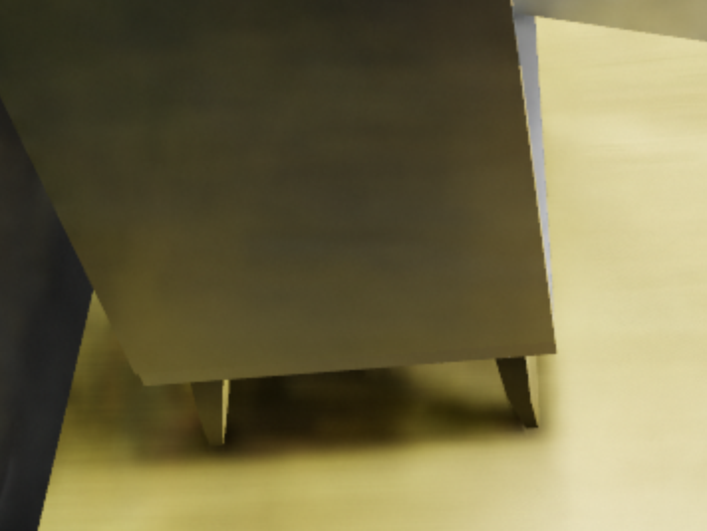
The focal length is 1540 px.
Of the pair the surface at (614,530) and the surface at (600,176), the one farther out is the surface at (600,176).
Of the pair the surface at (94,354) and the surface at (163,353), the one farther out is the surface at (94,354).
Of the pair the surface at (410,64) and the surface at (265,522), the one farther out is the surface at (265,522).
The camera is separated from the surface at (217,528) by one hundred twenty-three centimetres.
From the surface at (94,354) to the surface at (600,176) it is forty-eight centimetres.
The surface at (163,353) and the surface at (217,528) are seventeen centimetres apart.
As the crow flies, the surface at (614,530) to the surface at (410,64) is forty-four centimetres.
